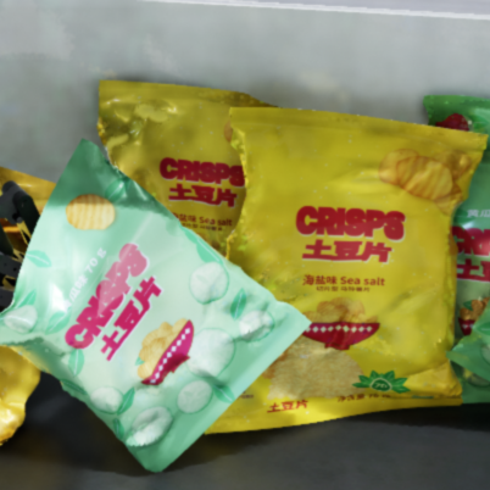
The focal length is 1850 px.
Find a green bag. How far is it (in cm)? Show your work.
Pixel: (148, 356)
Endpoints: (31, 236), (234, 401)
Size in pixels = sqrt((234 - 31)^2 + (401 - 236)^2) = 262 px
True size ≈ 18.3 cm
Distance from the camera = focal length * true size / size in pixels = 1850 * 18.3 / 262 = 129.2 cm
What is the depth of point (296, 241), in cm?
128.8
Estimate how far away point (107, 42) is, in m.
1.383
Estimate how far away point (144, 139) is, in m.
1.369
